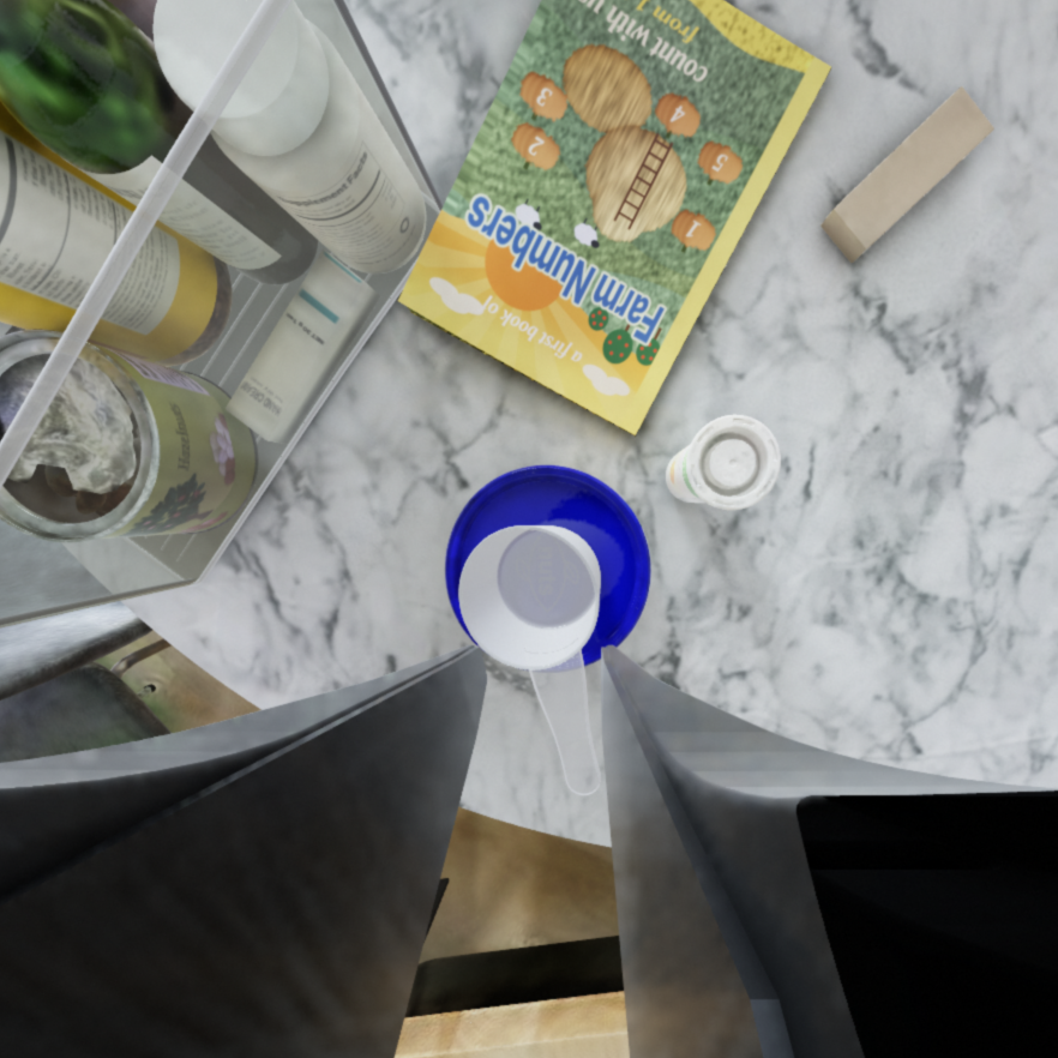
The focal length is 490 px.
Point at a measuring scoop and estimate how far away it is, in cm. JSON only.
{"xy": [526, 570], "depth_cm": 20.7}
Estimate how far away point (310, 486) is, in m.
0.272
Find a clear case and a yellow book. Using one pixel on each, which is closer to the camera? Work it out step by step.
Clear case: at (296, 174), depth ≈ 16.6 cm
Yellow book: at (711, 108), depth ≈ 23.5 cm
Compare the depths: 16.6 < 23.5
Closer: clear case
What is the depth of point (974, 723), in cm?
28.1
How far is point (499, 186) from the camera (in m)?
0.232
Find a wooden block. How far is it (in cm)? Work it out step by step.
Pixel: (917, 152)
Edge pixels: (888, 155), (925, 194)
Apparent size = √((925 − 888)² + (194 − 155)²) = 54 px
True size ≈ 2.5 cm
Depth = focal length × true size ÷ apparent size = 490 × 2.5 ÷ 54 = 22.7 cm
